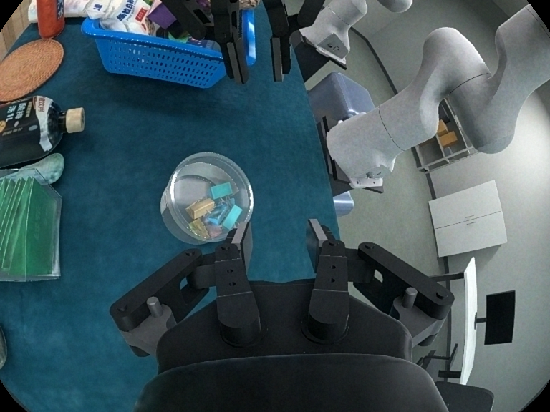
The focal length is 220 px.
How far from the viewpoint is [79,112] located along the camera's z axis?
17.9cm

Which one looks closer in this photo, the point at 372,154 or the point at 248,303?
the point at 248,303

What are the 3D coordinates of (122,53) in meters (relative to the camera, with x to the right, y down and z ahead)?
(-0.214, -0.214, 0.210)

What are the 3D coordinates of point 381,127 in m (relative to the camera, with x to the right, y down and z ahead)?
(0.207, -0.153, 0.385)

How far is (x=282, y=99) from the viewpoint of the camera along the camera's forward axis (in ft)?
1.483

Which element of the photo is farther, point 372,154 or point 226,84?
point 372,154

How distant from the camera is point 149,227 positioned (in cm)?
25.0

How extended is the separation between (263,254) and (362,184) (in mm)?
315

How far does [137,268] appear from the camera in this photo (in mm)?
228

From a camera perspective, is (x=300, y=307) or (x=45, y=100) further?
(x=45, y=100)

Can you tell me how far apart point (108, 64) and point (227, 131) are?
0.233m

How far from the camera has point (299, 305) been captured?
0.239 feet

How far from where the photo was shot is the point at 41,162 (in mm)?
163

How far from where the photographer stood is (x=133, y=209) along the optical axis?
0.243 m

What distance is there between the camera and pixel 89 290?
185 mm

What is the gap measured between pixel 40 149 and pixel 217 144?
262 mm

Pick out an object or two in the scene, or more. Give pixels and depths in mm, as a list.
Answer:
- blue basket [145,69]: 258 mm

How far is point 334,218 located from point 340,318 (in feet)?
1.311
